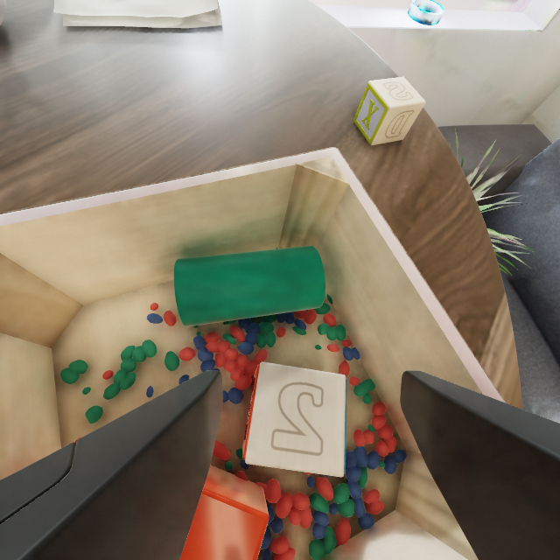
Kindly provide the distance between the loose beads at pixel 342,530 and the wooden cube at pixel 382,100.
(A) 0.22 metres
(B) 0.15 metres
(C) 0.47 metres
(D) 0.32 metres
A
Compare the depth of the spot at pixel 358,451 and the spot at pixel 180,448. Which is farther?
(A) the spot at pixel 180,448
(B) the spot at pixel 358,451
B
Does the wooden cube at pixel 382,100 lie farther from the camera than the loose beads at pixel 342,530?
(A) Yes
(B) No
A
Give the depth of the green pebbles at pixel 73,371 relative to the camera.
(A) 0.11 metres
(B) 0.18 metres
A
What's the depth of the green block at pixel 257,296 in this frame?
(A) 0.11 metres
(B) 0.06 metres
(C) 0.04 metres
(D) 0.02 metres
A
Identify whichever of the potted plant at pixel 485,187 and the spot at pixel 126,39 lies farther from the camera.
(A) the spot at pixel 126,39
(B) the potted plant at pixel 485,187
B
